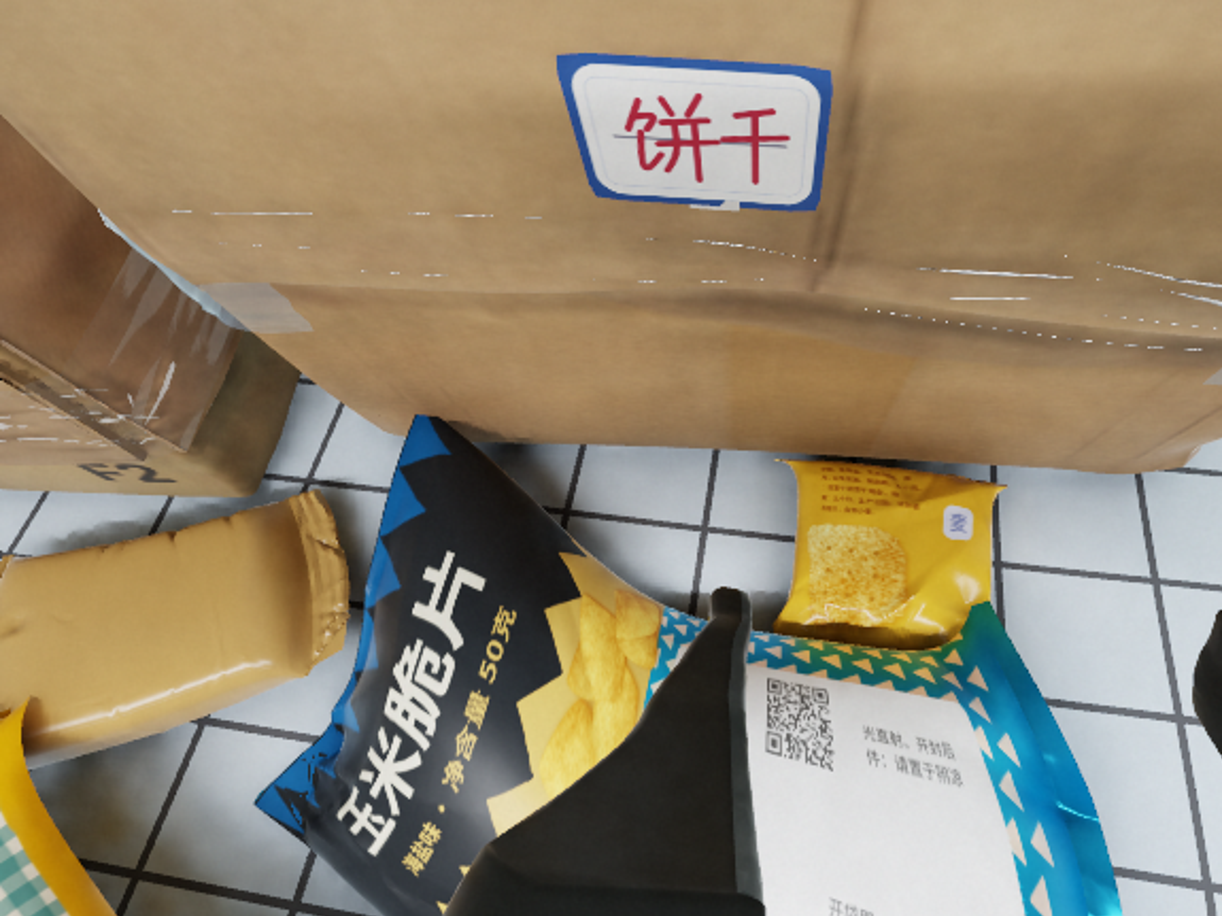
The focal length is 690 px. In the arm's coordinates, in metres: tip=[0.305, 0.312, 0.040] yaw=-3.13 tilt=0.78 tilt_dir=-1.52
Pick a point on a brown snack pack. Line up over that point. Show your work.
Brown snack pack: at (277, 606)
Spot straight below the gripper: (888, 689)
Gap right in the image ≈ -0.174 m
Gap up in the image ≈ 0.015 m
Image right, in the arm's axes = (cos(yaw), sin(yaw)) = (cos(-3.13), sin(-3.13)) = (-1.000, -0.012)
Image up, in the arm's axes = (-sin(yaw), cos(yaw)) = (0.012, -1.000)
Move = gap right × image right + gap up × image up = -0.174 × (-1.000, -0.012) + 0.015 × (0.012, -1.000) = (0.174, -0.013) m
Goal = tip + move = (0.305, 0.312) + (0.174, -0.013) = (0.479, 0.299) m
Length of the move = √(0.174² + (-0.013)²) = 0.174 m
Already lined up (within 0.02 m)? 0.174 ≥ 0.02, so no
